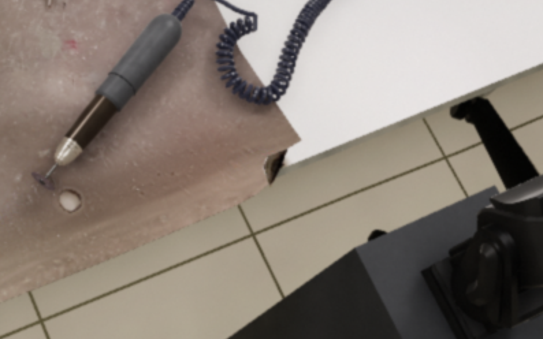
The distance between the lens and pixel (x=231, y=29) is 70.7 cm.
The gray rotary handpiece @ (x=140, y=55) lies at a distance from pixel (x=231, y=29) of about 8.8 cm.
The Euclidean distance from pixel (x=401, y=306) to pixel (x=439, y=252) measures 5.8 cm.
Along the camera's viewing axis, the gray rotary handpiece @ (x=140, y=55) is 66.0 cm out.
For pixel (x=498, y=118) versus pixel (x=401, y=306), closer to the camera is pixel (x=401, y=306).
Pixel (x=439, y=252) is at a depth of 70.2 cm.
